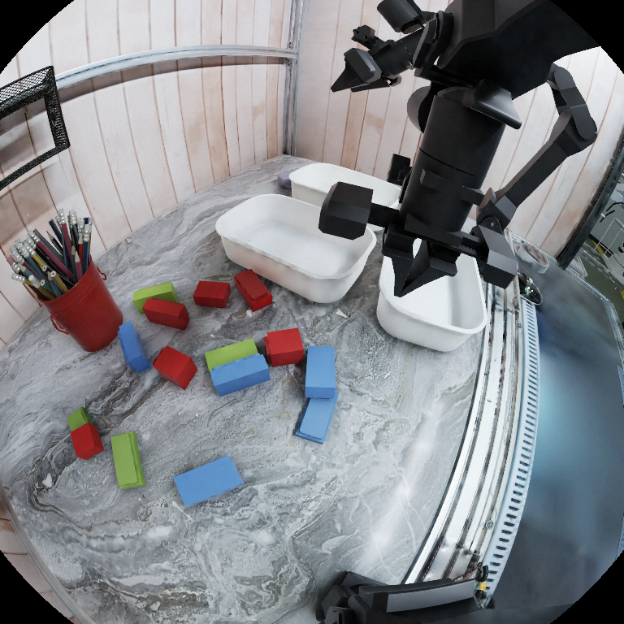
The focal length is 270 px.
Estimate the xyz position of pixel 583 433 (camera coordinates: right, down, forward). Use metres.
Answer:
(0.472, 0.211, 0.263)

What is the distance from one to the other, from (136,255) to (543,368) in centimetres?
78.3

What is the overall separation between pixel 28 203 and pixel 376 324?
2.144ft

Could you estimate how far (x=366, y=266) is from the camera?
463 millimetres

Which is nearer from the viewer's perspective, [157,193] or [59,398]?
[59,398]

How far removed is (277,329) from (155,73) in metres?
0.608

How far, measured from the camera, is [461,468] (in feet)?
0.832

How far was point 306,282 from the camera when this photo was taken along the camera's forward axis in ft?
1.180

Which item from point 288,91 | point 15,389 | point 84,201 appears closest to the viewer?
point 15,389

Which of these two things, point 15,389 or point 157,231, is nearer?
point 15,389

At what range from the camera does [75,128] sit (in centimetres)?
28.0

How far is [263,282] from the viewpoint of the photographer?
16.42 inches

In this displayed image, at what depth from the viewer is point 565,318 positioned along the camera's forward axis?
436 millimetres

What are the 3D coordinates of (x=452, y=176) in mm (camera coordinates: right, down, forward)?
(98, -94, 155)

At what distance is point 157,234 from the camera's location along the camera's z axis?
48.8 centimetres

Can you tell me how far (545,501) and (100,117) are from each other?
981 millimetres

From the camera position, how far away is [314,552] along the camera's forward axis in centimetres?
19.3

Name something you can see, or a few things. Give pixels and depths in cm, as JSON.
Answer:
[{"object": "red toy brick", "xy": [280, 353], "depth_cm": 30.4}, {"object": "green toy brick", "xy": [121, 453], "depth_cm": 21.8}, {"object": "black wire basket", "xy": [58, 145], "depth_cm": 23.4}, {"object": "blue toy brick", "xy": [250, 372], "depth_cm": 28.5}, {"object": "red pot", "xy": [90, 316], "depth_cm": 27.1}, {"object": "white container", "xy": [270, 245], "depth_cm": 47.3}]
